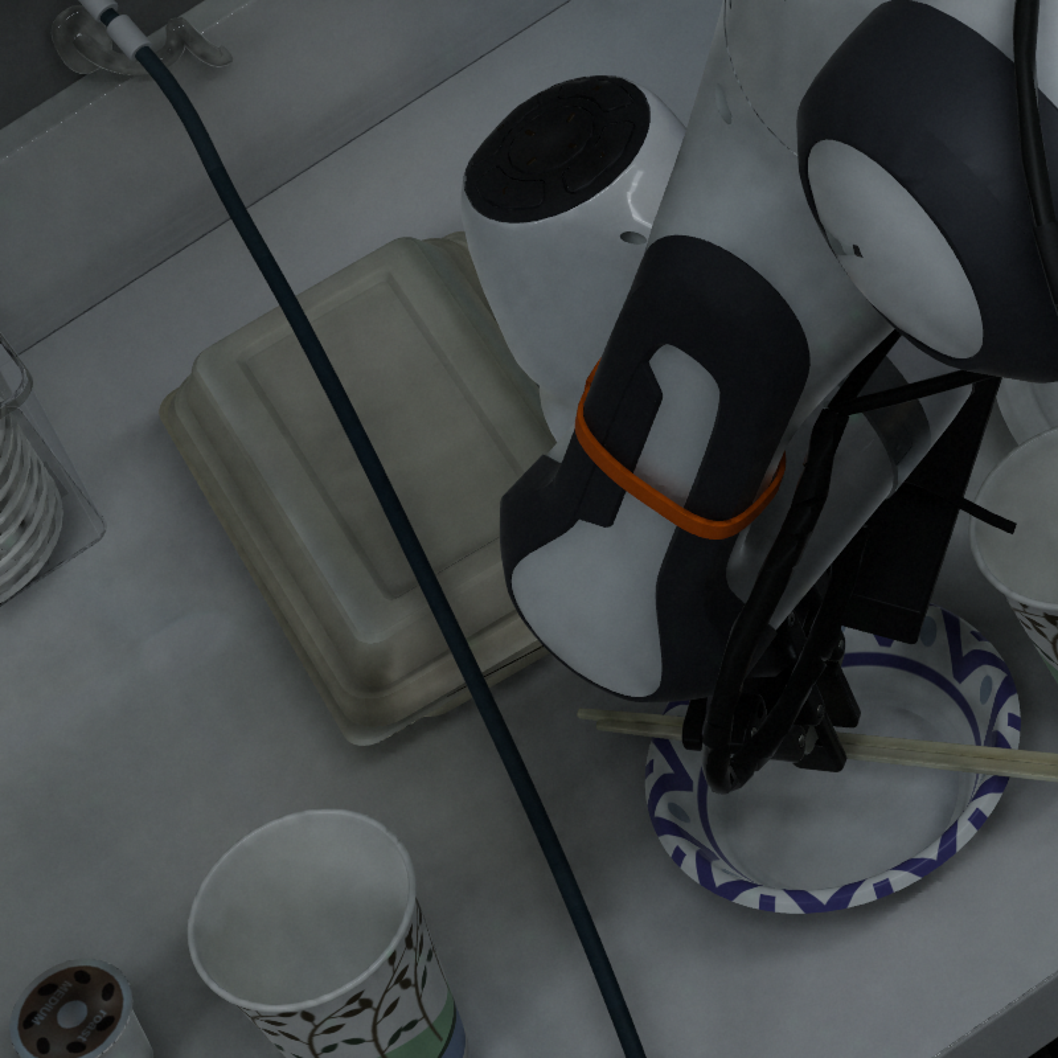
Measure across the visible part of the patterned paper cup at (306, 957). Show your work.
Actual size ≈ 8.5 cm
Opposite edges: (210, 988), (425, 920)
Size in pixels = √((425 − 210)² + (988 − 920)²) = 225 px
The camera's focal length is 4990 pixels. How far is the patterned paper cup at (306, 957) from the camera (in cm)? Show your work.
Distance = focal length × actual size / size in pixels = 4990 × 8.5 / 225 = 188.5 cm
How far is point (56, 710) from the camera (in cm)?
211.1
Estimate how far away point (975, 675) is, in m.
1.958
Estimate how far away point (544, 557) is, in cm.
162.1
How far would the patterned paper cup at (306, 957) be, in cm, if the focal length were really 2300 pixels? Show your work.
Distance = focal length × actual size / size in pixels = 2300 × 8.5 / 225 = 86.9 cm
